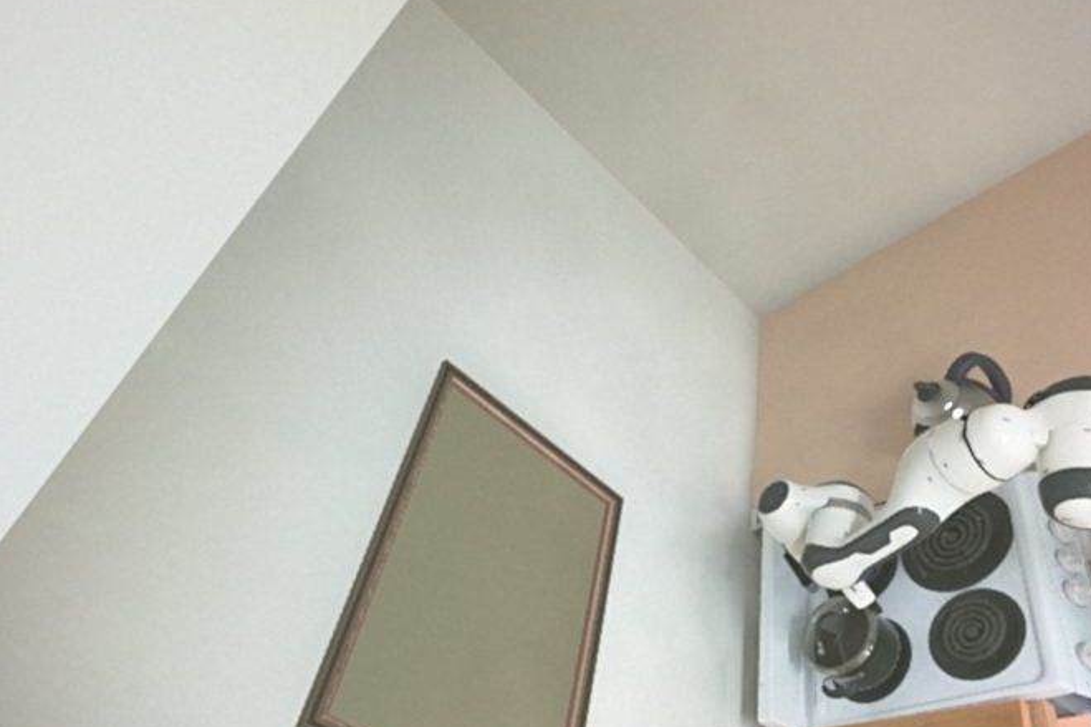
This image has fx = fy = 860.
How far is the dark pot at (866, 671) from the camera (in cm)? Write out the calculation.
Actual size ≈ 19.9 cm
Edges: (826, 696), (895, 632)
Size in pixels = √((895 - 826)² + (696 - 632)²) = 94 px
Distance from the camera = focal length · actual size / size in pixels = 860 · 19.9 / 94 = 182.1 cm
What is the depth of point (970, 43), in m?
2.232
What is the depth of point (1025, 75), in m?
2.255
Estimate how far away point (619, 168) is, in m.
2.721
